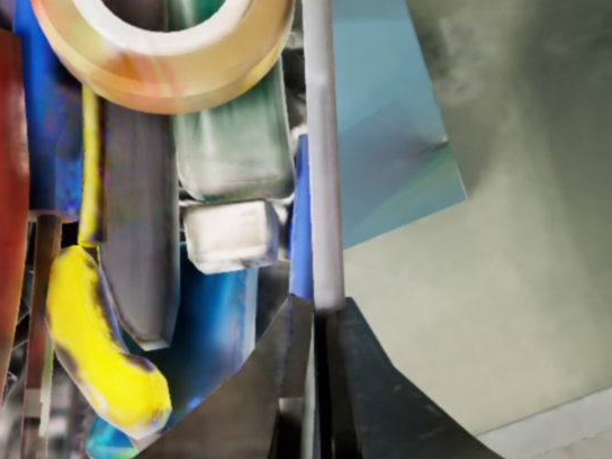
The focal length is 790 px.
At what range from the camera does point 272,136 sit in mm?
161

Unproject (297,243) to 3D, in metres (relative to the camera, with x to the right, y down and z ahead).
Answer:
(-0.002, 0.003, 0.157)

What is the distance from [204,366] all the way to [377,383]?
0.212ft

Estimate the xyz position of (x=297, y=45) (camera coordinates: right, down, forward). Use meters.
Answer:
(-0.002, -0.042, 0.185)

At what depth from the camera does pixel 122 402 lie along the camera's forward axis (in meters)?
0.140

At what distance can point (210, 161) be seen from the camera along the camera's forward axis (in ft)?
0.519

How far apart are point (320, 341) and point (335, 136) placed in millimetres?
36

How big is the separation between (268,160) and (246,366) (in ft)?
0.198

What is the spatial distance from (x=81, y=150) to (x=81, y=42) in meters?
0.022

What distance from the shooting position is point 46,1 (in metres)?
0.149

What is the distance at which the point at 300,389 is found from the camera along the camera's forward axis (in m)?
0.095

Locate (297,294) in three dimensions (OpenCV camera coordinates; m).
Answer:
(-0.002, 0.013, 0.153)

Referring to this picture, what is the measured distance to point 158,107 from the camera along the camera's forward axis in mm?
153

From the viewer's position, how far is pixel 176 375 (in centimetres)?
15.7

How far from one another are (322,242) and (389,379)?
0.041 m

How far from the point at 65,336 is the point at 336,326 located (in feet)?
0.177

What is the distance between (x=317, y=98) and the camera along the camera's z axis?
0.141 metres

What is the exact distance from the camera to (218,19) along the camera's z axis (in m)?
0.151
